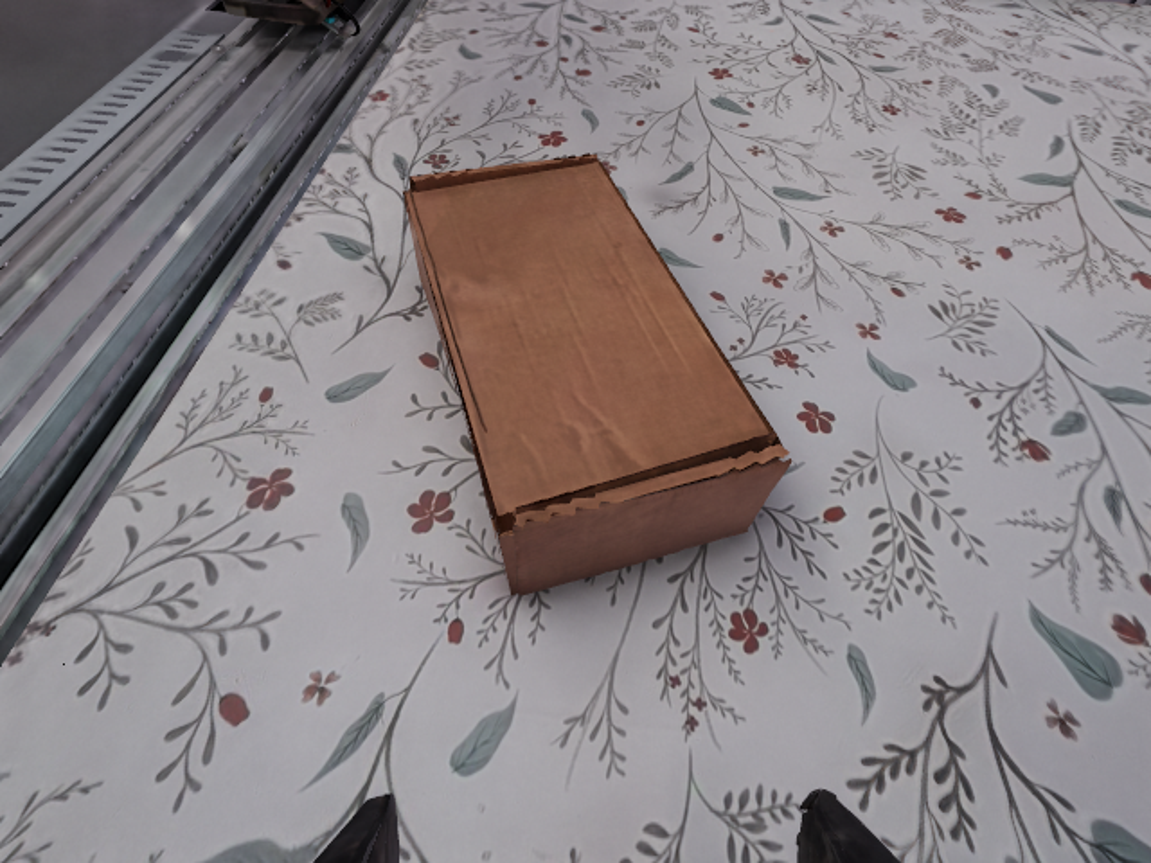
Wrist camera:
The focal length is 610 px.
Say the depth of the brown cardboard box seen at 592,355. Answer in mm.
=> 217
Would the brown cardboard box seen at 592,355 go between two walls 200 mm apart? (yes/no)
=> yes
